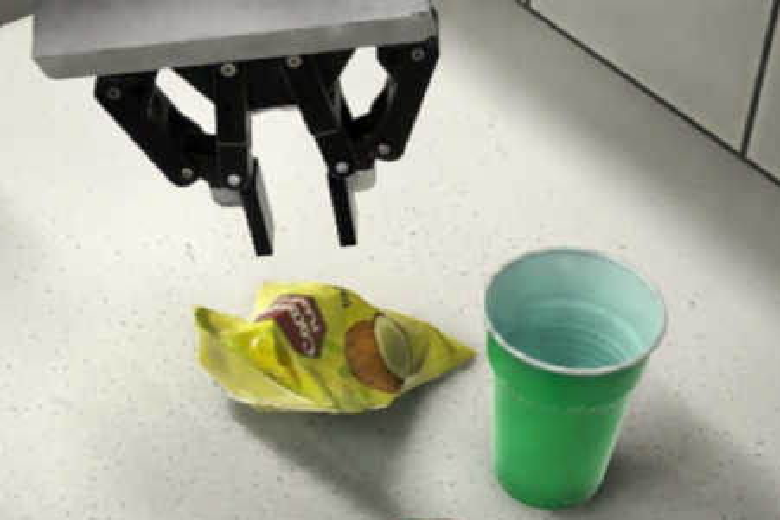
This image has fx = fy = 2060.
longest dimension the green plastic cup at x=543, y=410 135 mm
I'd like to know the width of the green plastic cup at x=543, y=410. 75 mm
How far off is the yellow snack bag at x=322, y=325 from whoever took this picture? 1082 mm
